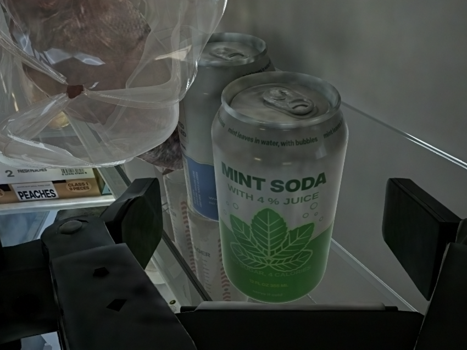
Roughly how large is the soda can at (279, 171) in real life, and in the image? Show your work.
Actual size ≈ 12.6 cm
Edge pixels: (279, 71), (279, 303)
Size in pixels = 303 − 71 = 232 px
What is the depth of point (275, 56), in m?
0.256
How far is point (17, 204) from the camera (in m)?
0.752
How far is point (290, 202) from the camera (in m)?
0.166
